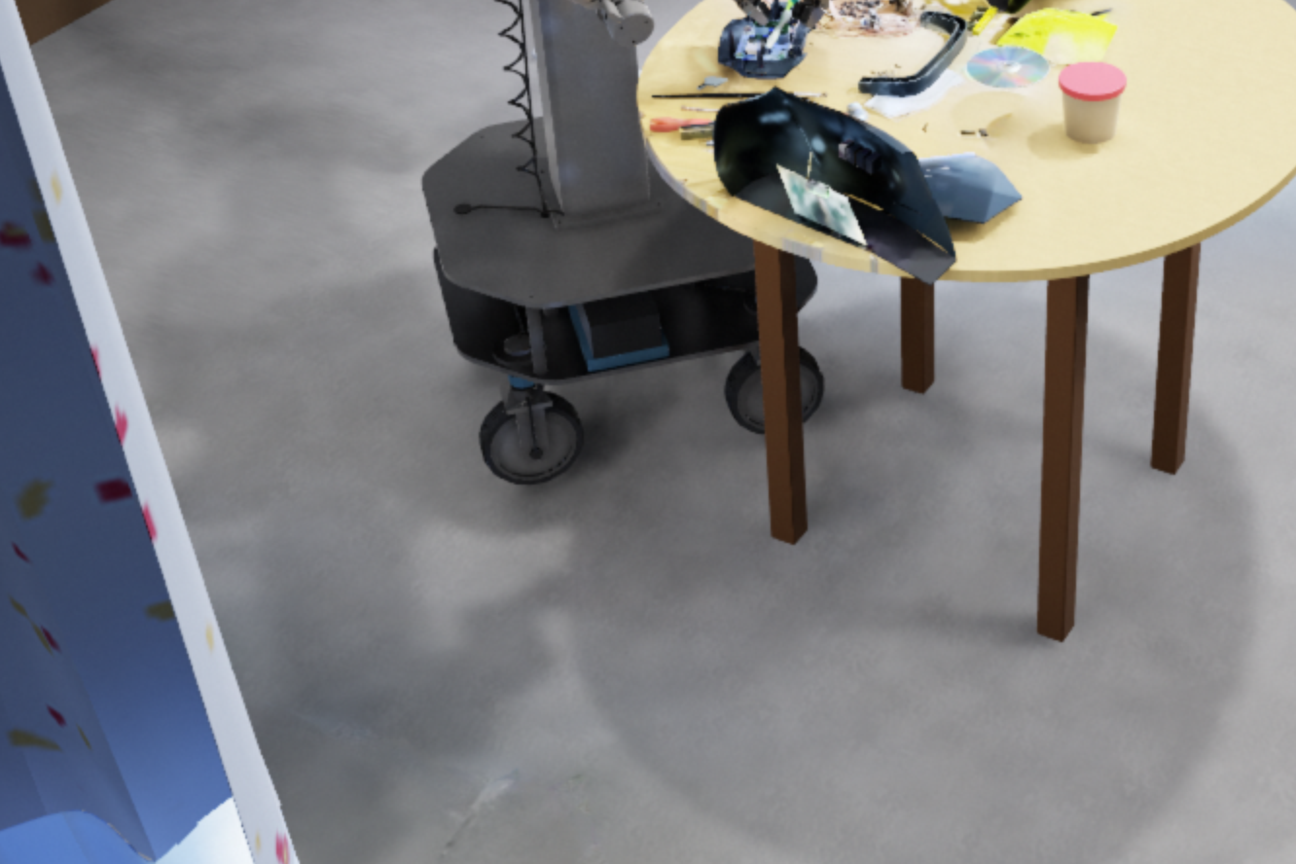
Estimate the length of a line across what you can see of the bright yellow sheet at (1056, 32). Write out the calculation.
Actual size ≈ 14.2 cm
Edges: (1018, 20), (1107, 50)
Apparent size = √((1107 − 1018)² + (50 − 20)²) = 94 px
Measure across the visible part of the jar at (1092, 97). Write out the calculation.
Actual size ≈ 11.5 cm
Edges: (1092, 60), (1092, 143)
Apparent size = 143 − 60 = 83 px
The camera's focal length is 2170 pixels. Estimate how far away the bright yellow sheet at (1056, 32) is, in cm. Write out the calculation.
Distance = focal length × actual size / apparent size = 2170 × 14.2 / 94 = 327.8 cm
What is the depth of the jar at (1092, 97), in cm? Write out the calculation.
Distance = focal length × actual size / apparent size = 2170 × 11.5 / 83 = 300.7 cm
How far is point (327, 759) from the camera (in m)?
3.086
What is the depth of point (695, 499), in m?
3.549
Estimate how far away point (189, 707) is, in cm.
174.4
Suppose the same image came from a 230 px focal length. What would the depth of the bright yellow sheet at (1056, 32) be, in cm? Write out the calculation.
Distance = focal length × actual size / apparent size = 230 × 14.2 / 94 = 34.7 cm
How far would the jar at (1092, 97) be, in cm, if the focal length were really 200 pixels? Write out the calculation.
Distance = focal length × actual size / apparent size = 200 × 11.5 / 83 = 27.7 cm
